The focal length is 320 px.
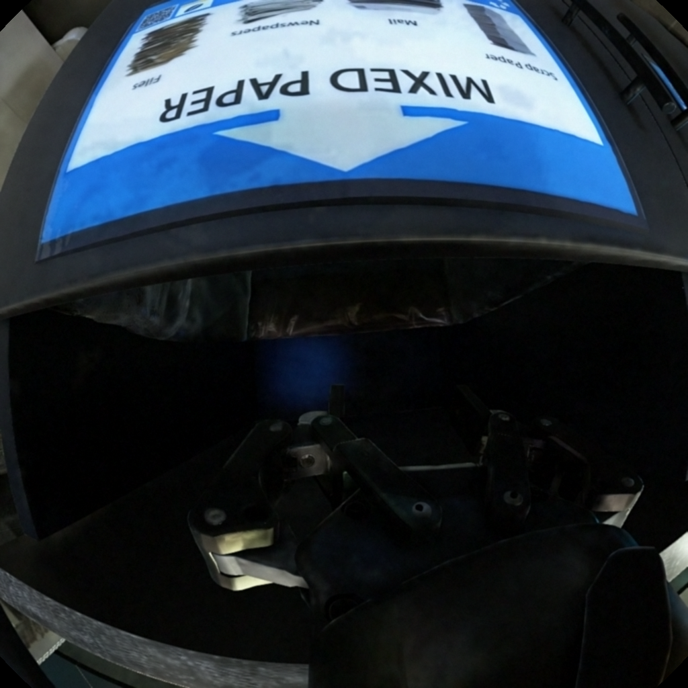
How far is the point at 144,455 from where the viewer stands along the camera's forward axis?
0.254 metres

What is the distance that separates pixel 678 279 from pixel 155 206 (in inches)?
11.43

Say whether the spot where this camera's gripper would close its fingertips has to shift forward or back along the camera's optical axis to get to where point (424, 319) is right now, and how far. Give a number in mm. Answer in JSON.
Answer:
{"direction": "forward", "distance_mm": 342}

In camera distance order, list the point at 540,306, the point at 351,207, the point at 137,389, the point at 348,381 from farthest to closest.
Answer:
the point at 348,381
the point at 540,306
the point at 137,389
the point at 351,207

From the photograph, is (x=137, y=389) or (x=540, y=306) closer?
(x=137, y=389)

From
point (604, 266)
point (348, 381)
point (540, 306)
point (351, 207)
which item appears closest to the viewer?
point (351, 207)

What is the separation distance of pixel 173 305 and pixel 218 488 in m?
0.202

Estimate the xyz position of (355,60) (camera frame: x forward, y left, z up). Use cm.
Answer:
(10.3, -0.5, 12.6)

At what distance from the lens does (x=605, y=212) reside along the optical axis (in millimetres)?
97

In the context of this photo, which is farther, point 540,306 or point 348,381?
point 348,381

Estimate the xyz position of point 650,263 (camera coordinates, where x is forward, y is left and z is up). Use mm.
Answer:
(112, -164, 43)

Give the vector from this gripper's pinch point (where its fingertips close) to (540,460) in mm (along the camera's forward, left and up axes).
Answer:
(-58, -54, -19)

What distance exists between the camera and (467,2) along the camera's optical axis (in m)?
0.111

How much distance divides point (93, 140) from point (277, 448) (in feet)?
0.554

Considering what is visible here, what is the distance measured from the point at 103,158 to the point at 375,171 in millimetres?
123

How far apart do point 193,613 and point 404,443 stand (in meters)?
0.354

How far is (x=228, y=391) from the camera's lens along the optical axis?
523mm

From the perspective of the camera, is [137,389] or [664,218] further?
[137,389]

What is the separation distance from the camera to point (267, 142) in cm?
9.8

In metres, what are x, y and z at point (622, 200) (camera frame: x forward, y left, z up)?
(0.098, -0.130, 0.067)

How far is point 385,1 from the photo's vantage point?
0.358ft

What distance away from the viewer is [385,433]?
1.626 ft

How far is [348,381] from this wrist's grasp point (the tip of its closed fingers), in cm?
53.0

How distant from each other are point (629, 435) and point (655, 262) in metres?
0.146

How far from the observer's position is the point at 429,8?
10.9 centimetres

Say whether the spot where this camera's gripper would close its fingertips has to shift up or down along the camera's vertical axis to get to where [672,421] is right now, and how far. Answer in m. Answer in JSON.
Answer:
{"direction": "down", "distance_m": 0.024}

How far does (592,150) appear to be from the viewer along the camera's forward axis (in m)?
0.100
